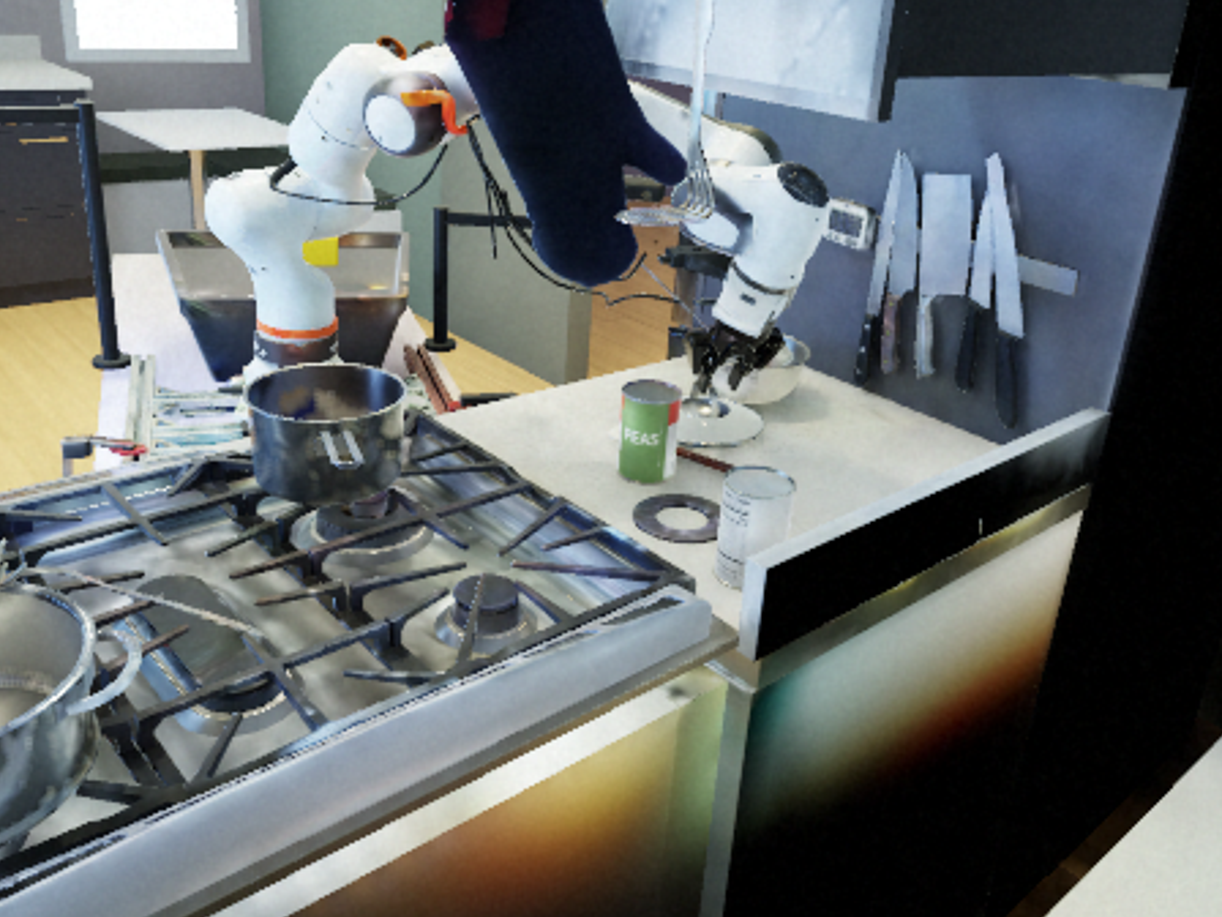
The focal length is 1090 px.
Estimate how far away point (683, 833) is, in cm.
108.6
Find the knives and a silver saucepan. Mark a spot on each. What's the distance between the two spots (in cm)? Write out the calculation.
Knives: at (1007, 274), depth ≈ 149.0 cm
Silver saucepan: at (334, 429), depth ≈ 111.1 cm
Difference in the image plane ≈ 83.1 cm
Depth difference = 149.0 - 111.1 = 37.9 cm
Straight-line distance = sqrt(difference in the image plane^2 + depth difference^2) = sqrt(83.1^2 + 37.9^2) = 91.3 cm
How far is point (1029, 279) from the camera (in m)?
1.47
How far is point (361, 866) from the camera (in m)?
0.81
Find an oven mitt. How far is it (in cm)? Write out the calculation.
Pixel: (587, 118)
Edges: (483, 118), (621, 62)
Apparent size = sqrt((621 - 483)^2 + (118 - 62)^2) = 149 px
True size ≈ 14.2 cm
Distance = focal length * true size / apparent size = 1090 * 14.2 / 149 = 103.9 cm
